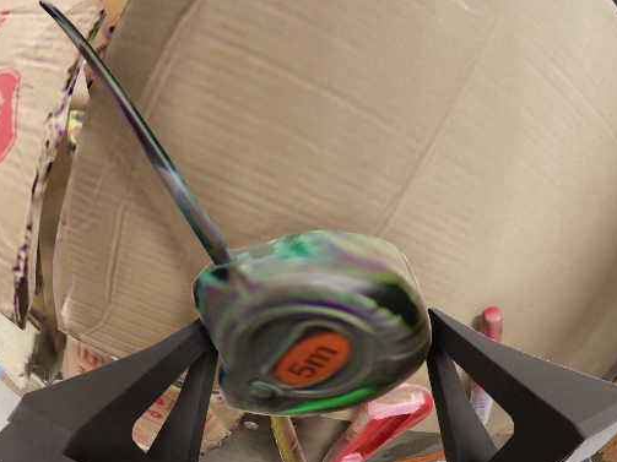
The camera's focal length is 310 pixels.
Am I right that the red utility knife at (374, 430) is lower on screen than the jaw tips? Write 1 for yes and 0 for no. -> 1
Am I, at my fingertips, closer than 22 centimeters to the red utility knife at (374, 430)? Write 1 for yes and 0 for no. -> 1
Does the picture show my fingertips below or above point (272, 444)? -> above
